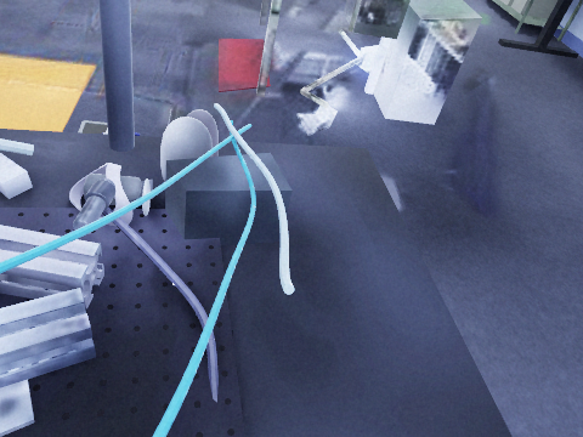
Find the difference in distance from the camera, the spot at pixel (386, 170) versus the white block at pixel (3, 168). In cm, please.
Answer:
151.3
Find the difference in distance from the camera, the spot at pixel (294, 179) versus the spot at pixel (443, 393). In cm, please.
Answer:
21.2
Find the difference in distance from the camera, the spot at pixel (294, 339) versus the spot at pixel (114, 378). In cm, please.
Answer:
8.0
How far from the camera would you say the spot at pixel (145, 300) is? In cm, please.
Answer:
45.3
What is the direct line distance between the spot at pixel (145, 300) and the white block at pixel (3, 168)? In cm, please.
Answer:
24.8
